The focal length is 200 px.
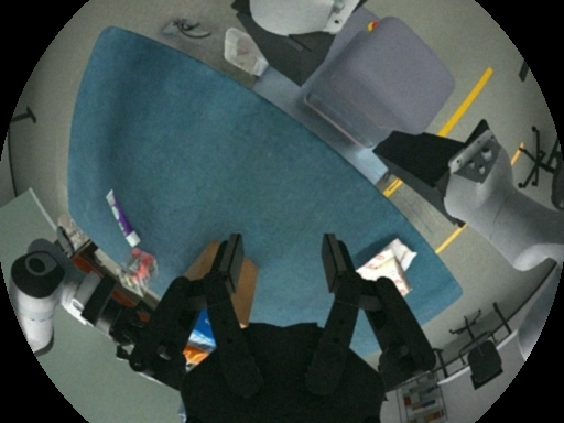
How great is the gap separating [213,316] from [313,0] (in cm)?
31.1

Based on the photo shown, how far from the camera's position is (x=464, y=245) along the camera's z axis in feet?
3.980

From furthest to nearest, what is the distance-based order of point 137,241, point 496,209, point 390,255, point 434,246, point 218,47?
point 434,246, point 218,47, point 137,241, point 390,255, point 496,209

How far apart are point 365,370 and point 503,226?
0.328 meters

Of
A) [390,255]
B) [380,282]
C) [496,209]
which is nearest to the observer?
[380,282]

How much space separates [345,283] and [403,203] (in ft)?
4.186

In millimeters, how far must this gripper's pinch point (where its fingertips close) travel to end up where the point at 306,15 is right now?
290

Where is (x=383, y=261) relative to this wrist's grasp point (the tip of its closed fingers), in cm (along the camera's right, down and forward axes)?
(20.7, 7.8, 21.8)

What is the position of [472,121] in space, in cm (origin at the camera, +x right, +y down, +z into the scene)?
(127.9, -60.4, 78.3)

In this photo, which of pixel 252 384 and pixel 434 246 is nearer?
pixel 252 384

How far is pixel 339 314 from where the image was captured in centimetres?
7.4

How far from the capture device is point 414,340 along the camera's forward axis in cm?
6.1

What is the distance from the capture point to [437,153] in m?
0.352

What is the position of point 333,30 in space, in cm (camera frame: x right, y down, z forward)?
(7.9, -28.0, 20.6)

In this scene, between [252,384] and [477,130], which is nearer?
[252,384]

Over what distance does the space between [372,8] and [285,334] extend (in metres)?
1.389

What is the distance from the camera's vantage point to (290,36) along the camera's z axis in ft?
0.738

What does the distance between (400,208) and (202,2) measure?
183.3 centimetres

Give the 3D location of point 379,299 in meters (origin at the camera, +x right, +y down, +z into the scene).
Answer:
(0.051, 0.046, 0.087)

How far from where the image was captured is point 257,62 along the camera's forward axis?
72.6 centimetres

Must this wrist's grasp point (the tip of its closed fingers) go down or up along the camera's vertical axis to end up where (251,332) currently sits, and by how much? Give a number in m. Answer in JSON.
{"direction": "down", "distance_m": 0.028}

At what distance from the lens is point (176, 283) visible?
9.0 centimetres

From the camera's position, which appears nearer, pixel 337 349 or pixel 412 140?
pixel 337 349

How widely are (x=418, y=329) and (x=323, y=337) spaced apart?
0.048 m

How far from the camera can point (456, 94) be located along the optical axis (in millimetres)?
732

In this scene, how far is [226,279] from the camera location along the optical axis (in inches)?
4.06

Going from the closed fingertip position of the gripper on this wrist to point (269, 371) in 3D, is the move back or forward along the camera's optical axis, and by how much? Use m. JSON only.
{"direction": "back", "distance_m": 0.081}
